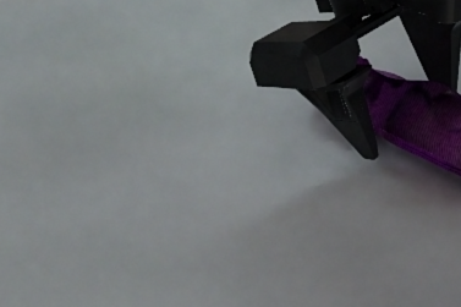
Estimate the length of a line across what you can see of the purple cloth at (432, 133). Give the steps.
True size ≈ 4.9 cm
Endpoints: (421, 157), (453, 90)
Apparent size = √((453 - 421)² + (157 - 90)²) = 74 px
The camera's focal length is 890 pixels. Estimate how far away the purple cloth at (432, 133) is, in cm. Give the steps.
Depth = focal length × true size / apparent size = 890 × 4.9 / 74 = 58.9 cm
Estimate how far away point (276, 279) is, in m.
0.508
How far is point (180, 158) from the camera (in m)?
0.604
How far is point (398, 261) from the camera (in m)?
0.515
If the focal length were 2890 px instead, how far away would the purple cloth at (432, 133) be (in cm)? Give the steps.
Depth = focal length × true size / apparent size = 2890 × 4.9 / 74 = 191.4 cm
